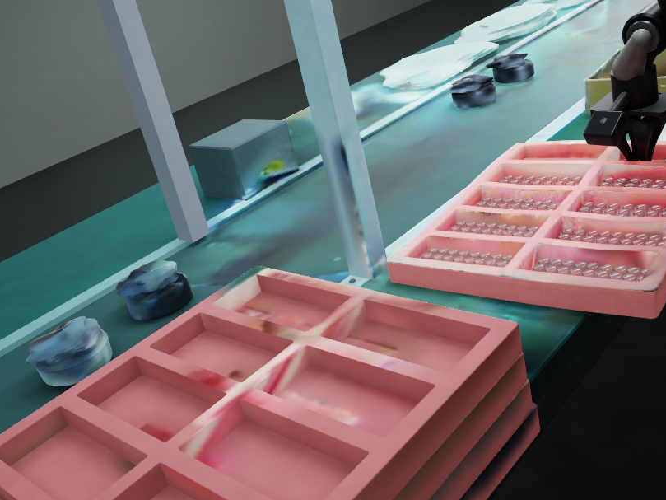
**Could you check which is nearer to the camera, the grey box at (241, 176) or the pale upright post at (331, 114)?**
the pale upright post

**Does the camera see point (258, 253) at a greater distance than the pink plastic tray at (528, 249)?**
yes

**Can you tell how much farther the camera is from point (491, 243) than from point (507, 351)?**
32.7cm

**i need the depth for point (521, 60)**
162.6cm

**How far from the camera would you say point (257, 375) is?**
60.4cm

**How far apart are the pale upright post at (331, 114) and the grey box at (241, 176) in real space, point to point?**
46.9cm

